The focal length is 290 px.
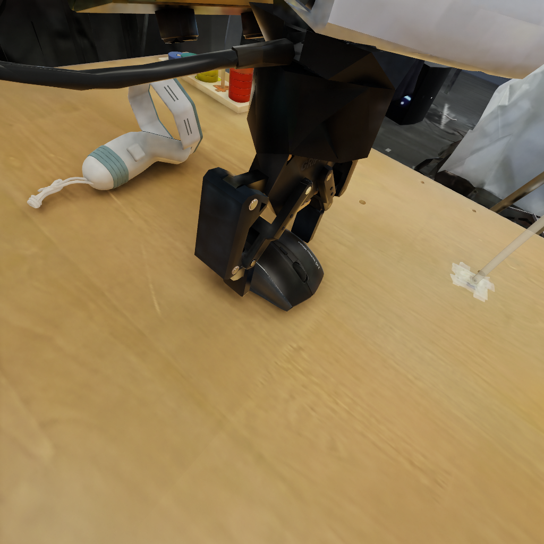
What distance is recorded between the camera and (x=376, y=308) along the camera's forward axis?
10.65 inches

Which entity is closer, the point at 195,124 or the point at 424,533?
the point at 424,533

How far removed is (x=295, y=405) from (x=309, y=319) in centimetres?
7.2

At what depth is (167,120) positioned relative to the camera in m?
0.419

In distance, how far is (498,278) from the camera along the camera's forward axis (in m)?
0.328

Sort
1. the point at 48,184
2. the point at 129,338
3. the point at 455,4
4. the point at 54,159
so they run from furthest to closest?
the point at 54,159 → the point at 48,184 → the point at 129,338 → the point at 455,4

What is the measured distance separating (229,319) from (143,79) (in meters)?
0.177

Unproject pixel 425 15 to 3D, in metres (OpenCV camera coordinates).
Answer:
(0.034, -0.056, 0.063)

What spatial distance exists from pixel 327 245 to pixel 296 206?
5.67 inches

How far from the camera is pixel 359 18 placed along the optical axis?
2.53 inches

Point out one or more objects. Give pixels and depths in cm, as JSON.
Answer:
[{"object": "white handheld controller", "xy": [106, 171], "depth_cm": 28.2}]

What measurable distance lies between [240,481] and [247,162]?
0.346m

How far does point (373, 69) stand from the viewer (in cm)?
11.7

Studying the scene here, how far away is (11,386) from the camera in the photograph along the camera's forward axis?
18.0cm

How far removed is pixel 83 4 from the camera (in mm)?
122

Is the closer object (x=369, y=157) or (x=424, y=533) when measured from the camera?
(x=424, y=533)

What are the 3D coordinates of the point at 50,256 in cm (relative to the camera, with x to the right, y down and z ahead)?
(-18.8, -1.3, 24.4)

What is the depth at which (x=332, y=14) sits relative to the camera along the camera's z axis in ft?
0.209
